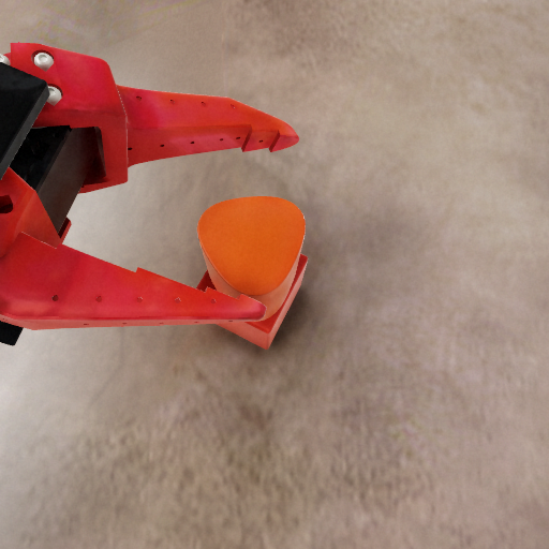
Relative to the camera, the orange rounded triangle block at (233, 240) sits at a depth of 14.4cm.
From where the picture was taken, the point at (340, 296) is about 21.7cm away.
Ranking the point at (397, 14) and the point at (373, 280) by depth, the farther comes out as the point at (397, 14).
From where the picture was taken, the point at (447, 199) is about 23.9cm away.
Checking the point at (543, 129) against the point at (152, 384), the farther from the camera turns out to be the point at (543, 129).
